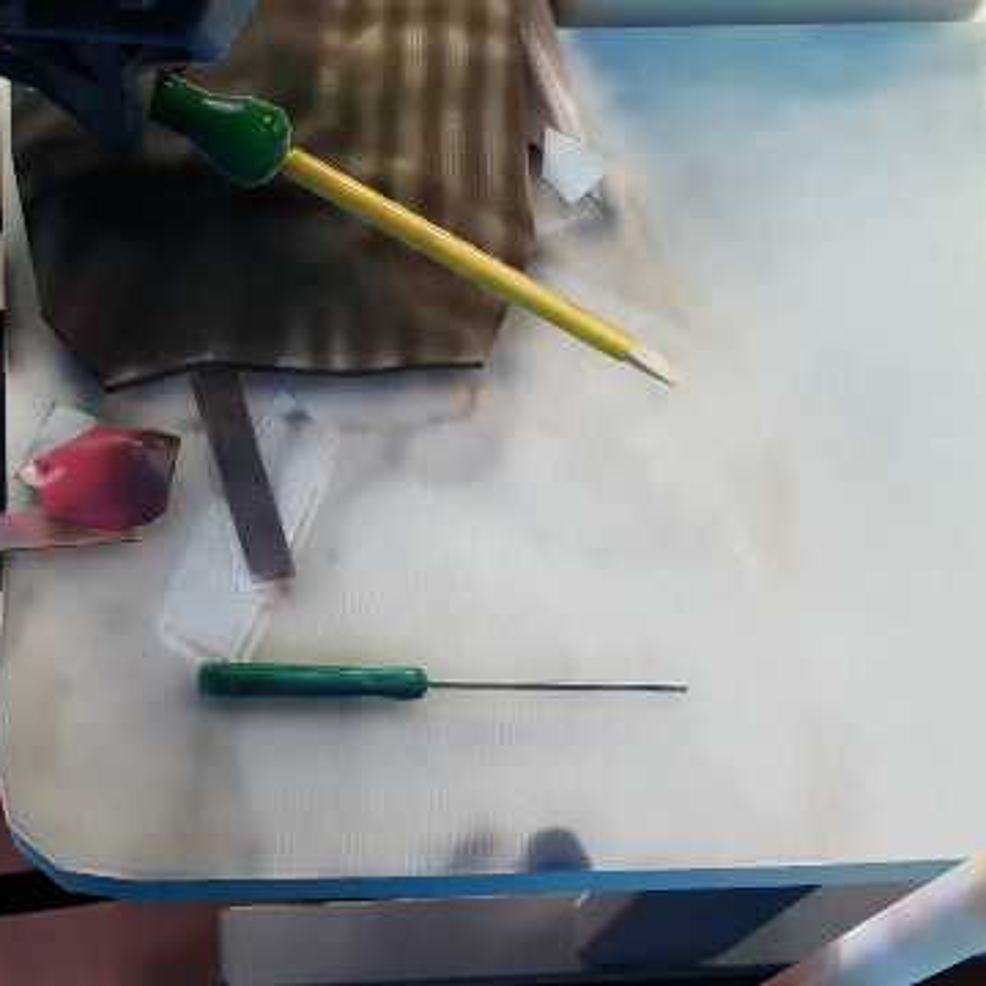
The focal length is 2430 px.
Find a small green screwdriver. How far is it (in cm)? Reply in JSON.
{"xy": [250, 680], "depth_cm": 59.4}
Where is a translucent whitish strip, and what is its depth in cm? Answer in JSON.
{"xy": [215, 584], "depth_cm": 60.9}
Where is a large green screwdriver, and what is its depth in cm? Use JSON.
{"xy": [228, 130], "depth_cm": 61.0}
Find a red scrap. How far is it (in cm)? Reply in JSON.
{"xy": [83, 480], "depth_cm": 60.7}
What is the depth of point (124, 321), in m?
0.619
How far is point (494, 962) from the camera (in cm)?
129.2
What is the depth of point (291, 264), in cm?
62.5
